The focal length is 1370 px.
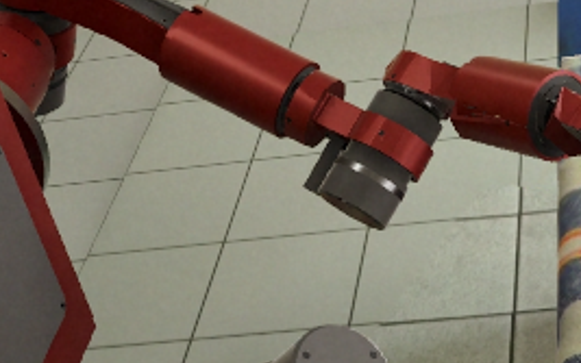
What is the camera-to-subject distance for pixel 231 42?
1.188 meters

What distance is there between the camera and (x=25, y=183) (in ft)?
3.625

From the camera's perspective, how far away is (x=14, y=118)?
1127 mm

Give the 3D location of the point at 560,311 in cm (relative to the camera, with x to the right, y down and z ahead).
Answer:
(23.4, 11.4, 117.4)

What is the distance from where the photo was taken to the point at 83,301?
1.186 meters

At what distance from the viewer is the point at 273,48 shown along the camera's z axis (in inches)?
46.70

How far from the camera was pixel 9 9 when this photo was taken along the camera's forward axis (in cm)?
129.3

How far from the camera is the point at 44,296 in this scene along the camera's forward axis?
1.108 m

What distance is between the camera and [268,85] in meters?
1.167

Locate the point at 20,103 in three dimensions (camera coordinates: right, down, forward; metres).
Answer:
(-0.215, -0.063, 1.129)

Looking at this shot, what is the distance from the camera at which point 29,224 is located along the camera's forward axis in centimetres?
109.6
